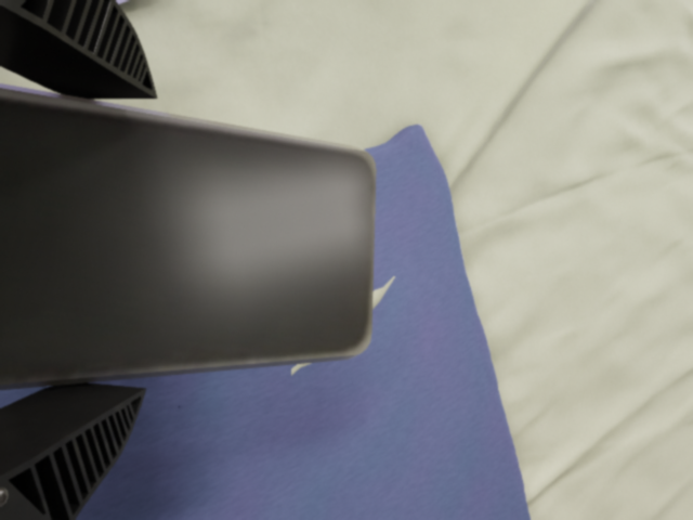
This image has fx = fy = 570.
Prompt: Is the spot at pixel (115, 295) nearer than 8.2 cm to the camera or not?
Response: Nope

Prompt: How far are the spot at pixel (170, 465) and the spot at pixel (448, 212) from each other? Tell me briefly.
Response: Just about 23.6 cm.

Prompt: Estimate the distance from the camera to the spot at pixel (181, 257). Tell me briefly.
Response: 17.7 cm.

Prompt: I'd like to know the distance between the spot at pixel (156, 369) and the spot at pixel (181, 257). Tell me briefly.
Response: My estimate is 3.5 cm.

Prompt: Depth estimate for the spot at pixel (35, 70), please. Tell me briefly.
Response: About 14.1 cm.

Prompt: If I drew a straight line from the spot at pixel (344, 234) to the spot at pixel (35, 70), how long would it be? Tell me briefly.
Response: Somewhere around 11.0 cm.

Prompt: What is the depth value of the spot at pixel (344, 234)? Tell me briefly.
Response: I'd estimate 21.0 cm.

